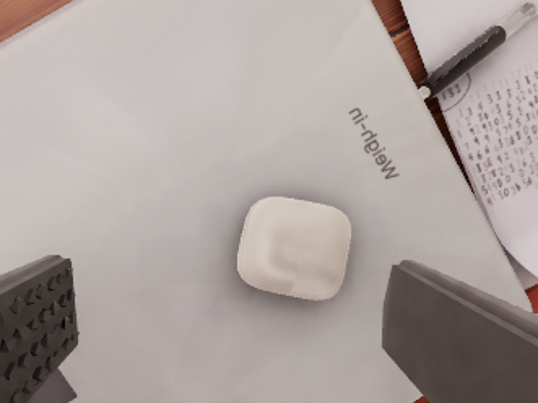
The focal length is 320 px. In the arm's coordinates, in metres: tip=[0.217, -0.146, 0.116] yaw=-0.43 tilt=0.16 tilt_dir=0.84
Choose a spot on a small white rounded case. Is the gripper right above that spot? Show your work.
Small white rounded case: at (277, 262)
Going straight down, the gripper lands at: (223, 266)
Error right in the image ~ 0.023 m
Error up in the image ~ 0.006 m
Image right, in the arm's axes = (cos(yaw), sin(yaw)) = (cos(-0.43), sin(-0.43)) = (0.909, -0.417)
Image up, in the arm's axes = (-sin(yaw), cos(yaw)) = (0.417, 0.909)
Move = error right * image right + error up * image up = 0.023 * (0.909, -0.417) + 0.006 * (0.417, 0.909) = (0.023, -0.004) m
Goal = tip + move = (0.217, -0.146) + (0.023, -0.004) = (0.240, -0.150) m
Length of the move = sqrt(0.023**2 + (-0.004)**2) = 0.023 m
Lined up (within 0.02 m)? 0.023 >= 0.02, so no
